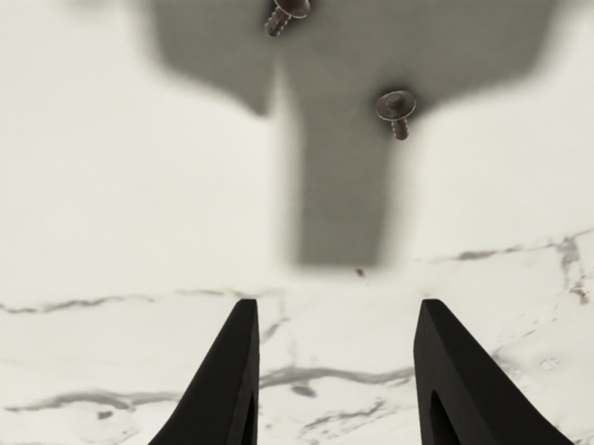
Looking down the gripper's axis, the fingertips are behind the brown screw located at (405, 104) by 38 millimetres.
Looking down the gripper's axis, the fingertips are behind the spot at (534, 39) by 42 millimetres.
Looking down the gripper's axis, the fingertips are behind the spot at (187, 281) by 45 millimetres.
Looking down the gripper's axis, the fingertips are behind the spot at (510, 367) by 44 millimetres.
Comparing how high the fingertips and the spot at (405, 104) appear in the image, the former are lower.
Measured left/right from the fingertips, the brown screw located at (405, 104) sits 15 millimetres to the right.
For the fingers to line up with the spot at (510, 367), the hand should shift 60 millimetres to the right.
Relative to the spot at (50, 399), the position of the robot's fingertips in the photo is higher.
